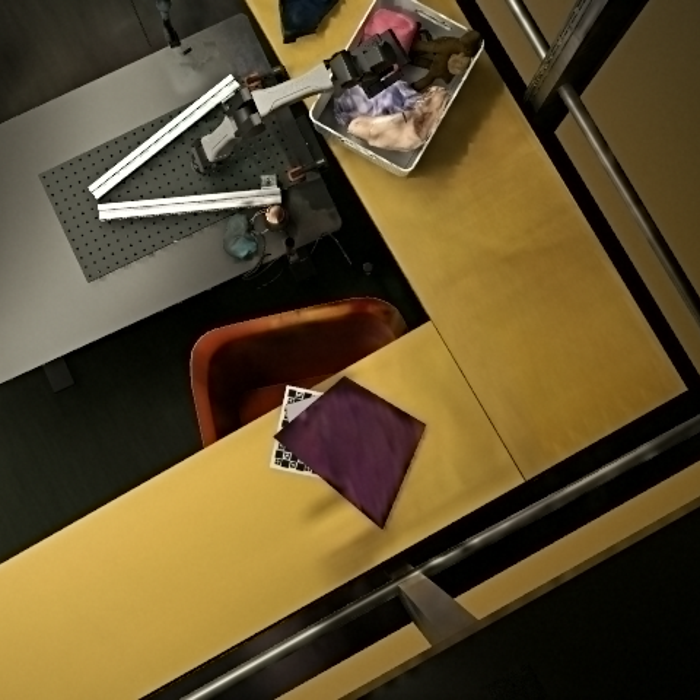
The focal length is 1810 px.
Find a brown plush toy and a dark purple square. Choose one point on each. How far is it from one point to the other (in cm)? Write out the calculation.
Brown plush toy: pixel (451, 63), depth ≈ 442.6 cm
Dark purple square: pixel (358, 436), depth ≈ 450.1 cm
Difference in the image plane ≈ 94.4 cm
Depth difference = 450.1 - 442.6 = 7.5 cm
Distance = √(difference in the image plane² + depth difference²) = √(94.4² + 7.5²) = 94.7 cm
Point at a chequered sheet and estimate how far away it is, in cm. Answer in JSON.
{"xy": [277, 457], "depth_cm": 451.7}
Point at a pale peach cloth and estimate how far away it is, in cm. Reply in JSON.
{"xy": [413, 127], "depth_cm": 444.2}
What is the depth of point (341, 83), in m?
4.12
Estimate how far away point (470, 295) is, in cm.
451.3
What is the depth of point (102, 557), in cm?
453.3
